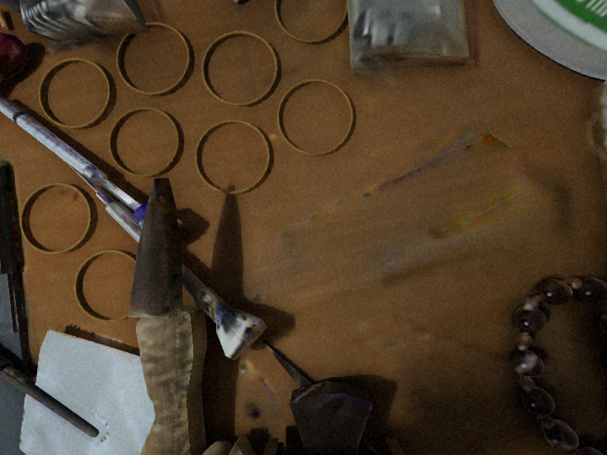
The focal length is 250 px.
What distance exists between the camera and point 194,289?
0.098 metres

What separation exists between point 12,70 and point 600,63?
241mm

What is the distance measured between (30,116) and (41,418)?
0.125 meters

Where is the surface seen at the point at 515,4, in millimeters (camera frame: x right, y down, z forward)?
(86, -86, 109)

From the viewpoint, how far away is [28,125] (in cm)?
11.8

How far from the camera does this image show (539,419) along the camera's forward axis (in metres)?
0.084

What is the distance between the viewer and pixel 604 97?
0.099 m

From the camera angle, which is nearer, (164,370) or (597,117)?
(164,370)

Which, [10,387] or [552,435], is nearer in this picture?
[552,435]

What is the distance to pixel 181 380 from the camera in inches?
3.31

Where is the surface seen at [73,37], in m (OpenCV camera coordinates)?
(-0.097, -0.077, 0.128)

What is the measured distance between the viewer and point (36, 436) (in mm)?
96

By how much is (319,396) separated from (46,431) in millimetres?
111

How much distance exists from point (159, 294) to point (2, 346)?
8.4cm

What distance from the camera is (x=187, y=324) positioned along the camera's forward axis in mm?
87

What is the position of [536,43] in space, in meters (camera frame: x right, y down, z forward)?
(0.098, -0.073, 0.110)

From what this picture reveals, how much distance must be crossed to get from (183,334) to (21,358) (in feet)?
0.259

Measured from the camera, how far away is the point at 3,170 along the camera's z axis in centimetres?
12.1

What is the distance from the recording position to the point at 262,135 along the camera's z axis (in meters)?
0.115

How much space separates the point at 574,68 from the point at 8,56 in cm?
23.5
